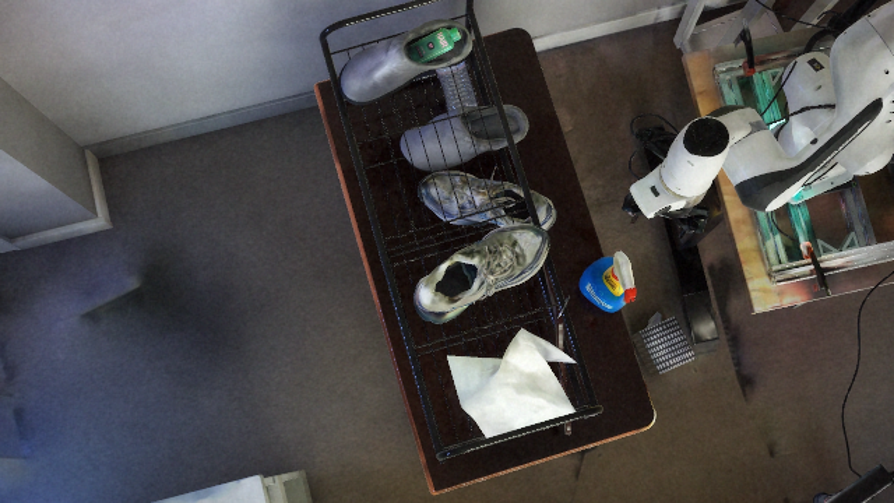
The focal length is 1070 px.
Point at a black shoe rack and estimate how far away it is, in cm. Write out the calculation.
Pixel: (411, 351)
Opposite edges: (377, 246), (531, 198)
Size in pixels = √((531 − 377)² + (246 − 198)²) = 161 px
Physical size ≈ 29.8 cm
Depth = focal length × physical size ÷ size in pixels = 1070 × 29.8 ÷ 161 = 198.0 cm
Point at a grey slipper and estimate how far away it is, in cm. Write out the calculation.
Pixel: (376, 73)
Opposite edges: (339, 89), (467, 31)
Size in pixels = √((467 − 339)² + (89 − 31)²) = 141 px
Physical size ≈ 26.3 cm
Depth = focal length × physical size ÷ size in pixels = 1070 × 26.3 ÷ 141 = 199.6 cm
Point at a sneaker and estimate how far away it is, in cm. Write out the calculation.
Pixel: (470, 274)
Opposite edges: (415, 304), (548, 235)
Size in pixels = √((548 − 415)² + (304 − 235)²) = 150 px
Physical size ≈ 27.1 cm
Depth = focal length × physical size ÷ size in pixels = 1070 × 27.1 ÷ 150 = 193.3 cm
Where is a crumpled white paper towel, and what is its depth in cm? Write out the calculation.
Pixel: (493, 394)
Opposite edges: (458, 397), (576, 362)
Size in pixels = √((576 − 458)² + (397 − 362)²) = 123 px
Physical size ≈ 22.2 cm
Depth = focal length × physical size ÷ size in pixels = 1070 × 22.2 ÷ 123 = 193.1 cm
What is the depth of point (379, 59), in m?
1.948
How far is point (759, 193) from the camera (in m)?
1.702
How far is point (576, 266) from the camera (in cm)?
227.4
